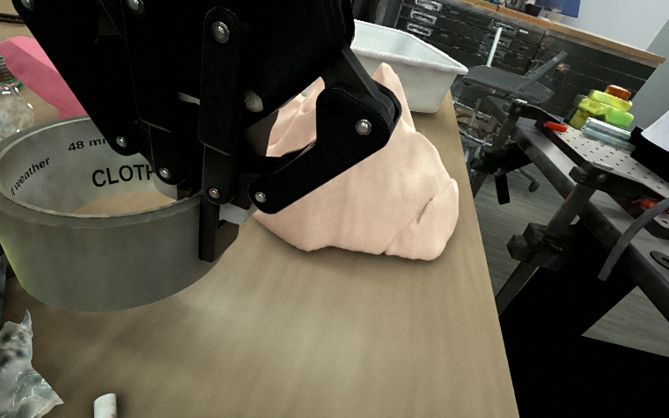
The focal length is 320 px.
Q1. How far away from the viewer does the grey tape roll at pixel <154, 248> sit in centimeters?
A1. Around 12.9 centimetres

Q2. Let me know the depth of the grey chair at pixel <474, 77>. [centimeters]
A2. Around 174.4 centimetres

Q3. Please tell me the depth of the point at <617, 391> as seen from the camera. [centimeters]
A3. Around 82.3 centimetres

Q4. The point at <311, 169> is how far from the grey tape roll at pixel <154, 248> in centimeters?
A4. Around 7.1 centimetres

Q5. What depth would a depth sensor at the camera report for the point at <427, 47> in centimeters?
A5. Around 62.9 centimetres

